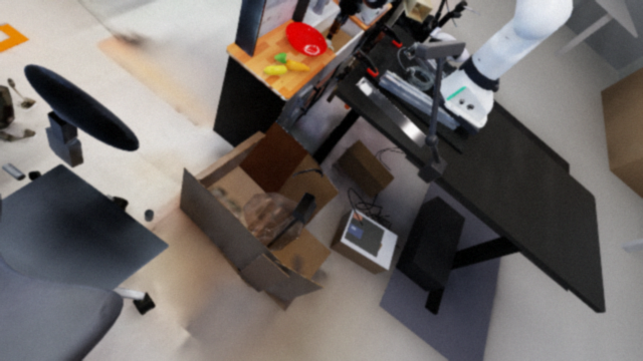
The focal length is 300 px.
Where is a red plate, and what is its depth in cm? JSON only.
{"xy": [298, 31], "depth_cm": 127.4}
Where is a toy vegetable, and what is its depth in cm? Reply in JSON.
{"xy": [290, 64], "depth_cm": 112.0}
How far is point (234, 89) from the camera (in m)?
1.26
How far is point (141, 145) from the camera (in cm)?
137.3
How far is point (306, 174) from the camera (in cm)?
130.7
